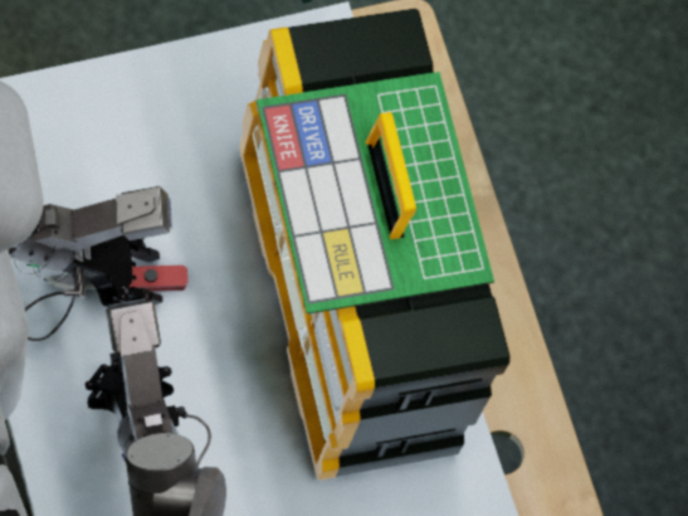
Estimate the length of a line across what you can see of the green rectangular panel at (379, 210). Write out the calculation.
Physical size ≈ 22.9 cm
Opposite edges: (350, 85), (400, 298)
Size in the image = sqrt((400 - 350)^2 + (298 - 85)^2) = 219 px
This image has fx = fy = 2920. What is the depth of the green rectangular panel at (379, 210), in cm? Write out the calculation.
Depth = focal length * physical size / size in the image = 2920 * 22.9 / 219 = 305.3 cm
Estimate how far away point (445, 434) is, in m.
3.064
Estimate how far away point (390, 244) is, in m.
2.869
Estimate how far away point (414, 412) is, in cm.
293.1
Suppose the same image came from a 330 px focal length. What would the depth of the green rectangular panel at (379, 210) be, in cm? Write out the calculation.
Depth = focal length * physical size / size in the image = 330 * 22.9 / 219 = 34.5 cm
